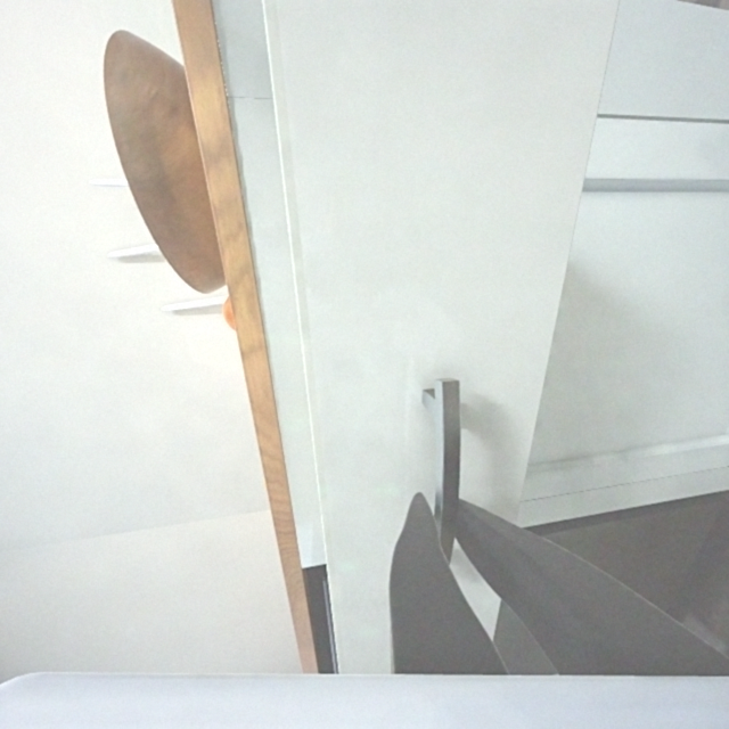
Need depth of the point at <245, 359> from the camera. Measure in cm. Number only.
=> 27.6
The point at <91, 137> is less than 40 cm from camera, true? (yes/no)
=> no
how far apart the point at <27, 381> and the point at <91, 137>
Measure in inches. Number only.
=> 30.8
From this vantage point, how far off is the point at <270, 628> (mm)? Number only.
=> 1465
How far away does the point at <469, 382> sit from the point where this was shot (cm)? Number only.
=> 13.5
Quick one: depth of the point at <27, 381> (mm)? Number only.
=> 885
